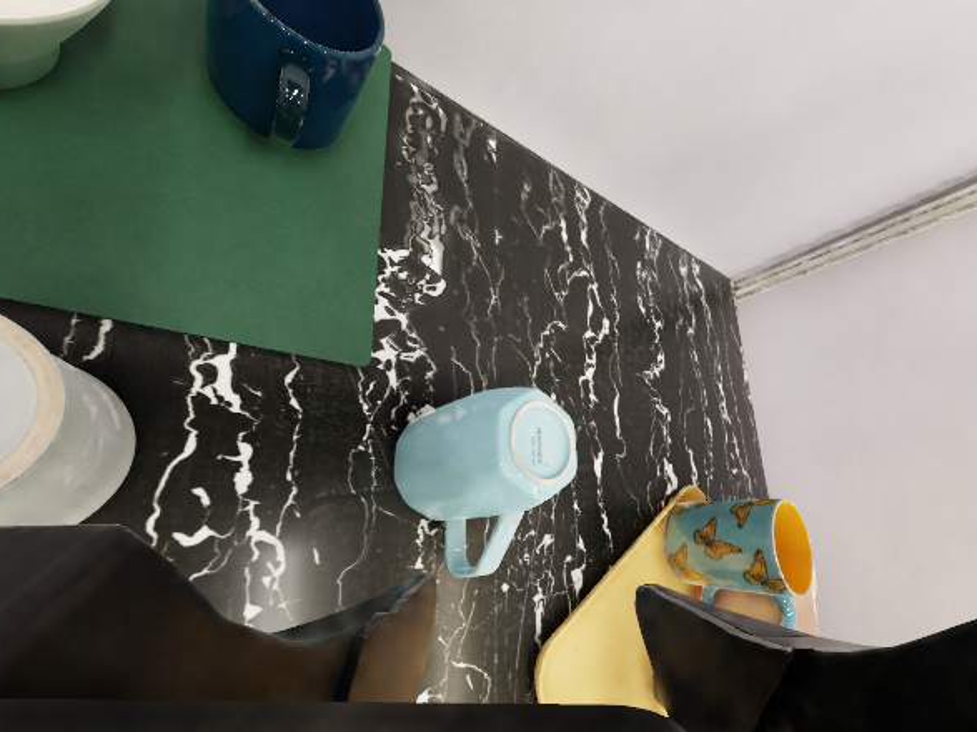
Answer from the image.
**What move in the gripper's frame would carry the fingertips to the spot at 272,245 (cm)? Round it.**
left: 16 centimeters / up: 7 centimeters / forward: 20 centimeters

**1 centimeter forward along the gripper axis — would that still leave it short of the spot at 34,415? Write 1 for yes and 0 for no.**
1

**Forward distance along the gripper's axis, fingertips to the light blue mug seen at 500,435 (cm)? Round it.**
9 centimeters

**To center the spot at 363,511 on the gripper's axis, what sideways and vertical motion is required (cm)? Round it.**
left: 11 centimeters / down: 8 centimeters

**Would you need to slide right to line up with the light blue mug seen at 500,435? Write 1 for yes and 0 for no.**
0

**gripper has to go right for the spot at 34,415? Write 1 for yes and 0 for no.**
0

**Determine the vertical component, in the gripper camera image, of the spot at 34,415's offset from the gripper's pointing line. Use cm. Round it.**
up: 5 centimeters

